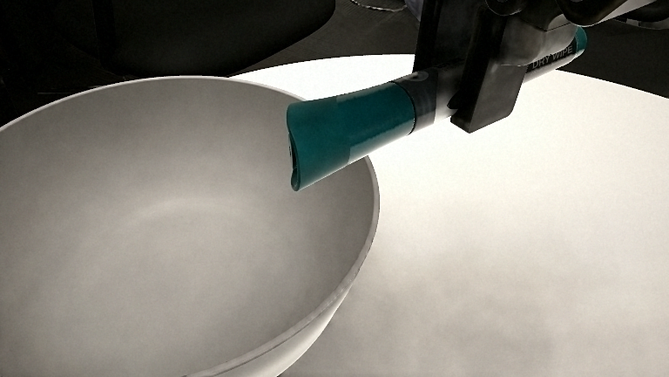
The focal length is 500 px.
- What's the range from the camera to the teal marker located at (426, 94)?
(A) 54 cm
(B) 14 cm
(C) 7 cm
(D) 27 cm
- (B) 14 cm
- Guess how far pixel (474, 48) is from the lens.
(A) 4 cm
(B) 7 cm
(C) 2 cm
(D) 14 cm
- (D) 14 cm
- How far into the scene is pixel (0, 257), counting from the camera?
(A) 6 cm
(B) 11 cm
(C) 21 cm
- (C) 21 cm
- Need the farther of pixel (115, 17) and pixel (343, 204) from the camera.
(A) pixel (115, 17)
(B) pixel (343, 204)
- (A) pixel (115, 17)
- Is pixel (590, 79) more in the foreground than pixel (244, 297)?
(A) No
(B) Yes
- (A) No
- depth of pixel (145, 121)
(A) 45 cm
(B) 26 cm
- (B) 26 cm
